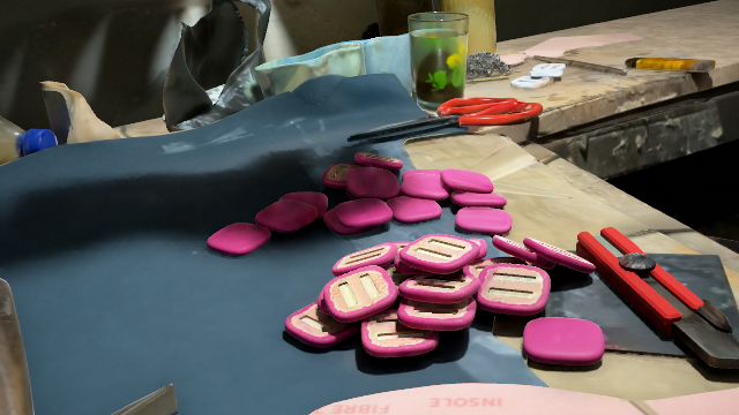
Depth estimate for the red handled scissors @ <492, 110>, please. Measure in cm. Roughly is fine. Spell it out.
seventy-four centimetres
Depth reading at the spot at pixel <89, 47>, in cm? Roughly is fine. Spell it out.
ninety-eight centimetres
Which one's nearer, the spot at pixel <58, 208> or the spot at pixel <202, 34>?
the spot at pixel <58, 208>
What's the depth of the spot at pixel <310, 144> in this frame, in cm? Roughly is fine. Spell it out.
seventy-two centimetres
